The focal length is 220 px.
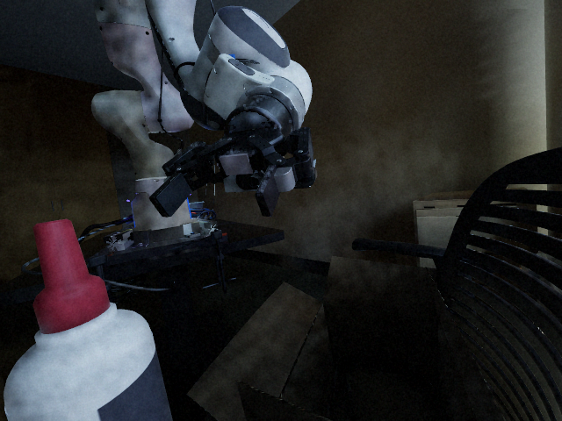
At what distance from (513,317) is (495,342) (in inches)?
2.30

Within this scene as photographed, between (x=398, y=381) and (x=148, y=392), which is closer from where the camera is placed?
(x=148, y=392)

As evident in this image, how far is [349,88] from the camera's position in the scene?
178.6 cm

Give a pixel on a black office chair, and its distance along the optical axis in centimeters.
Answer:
(518, 374), 26.8 centimeters

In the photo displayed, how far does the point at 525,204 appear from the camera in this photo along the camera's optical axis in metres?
0.859

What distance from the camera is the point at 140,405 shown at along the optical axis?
0.244 feet

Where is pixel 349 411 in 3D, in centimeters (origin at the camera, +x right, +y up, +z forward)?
(12.2, -35.8, 39.6)

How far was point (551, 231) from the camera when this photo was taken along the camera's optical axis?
1.101m

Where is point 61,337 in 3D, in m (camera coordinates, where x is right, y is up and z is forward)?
(-0.066, -0.038, 0.067)

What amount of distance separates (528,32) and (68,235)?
6.283 feet

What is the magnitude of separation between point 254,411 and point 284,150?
0.833 feet

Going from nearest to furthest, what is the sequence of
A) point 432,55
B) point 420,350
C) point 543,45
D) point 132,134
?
point 420,350
point 132,134
point 543,45
point 432,55

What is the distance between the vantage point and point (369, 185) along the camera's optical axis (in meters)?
1.784

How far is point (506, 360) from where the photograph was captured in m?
0.298

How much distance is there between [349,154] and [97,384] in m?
1.974

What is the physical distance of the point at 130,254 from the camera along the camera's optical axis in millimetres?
503

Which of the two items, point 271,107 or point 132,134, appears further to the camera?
point 132,134

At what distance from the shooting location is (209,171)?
0.225 meters
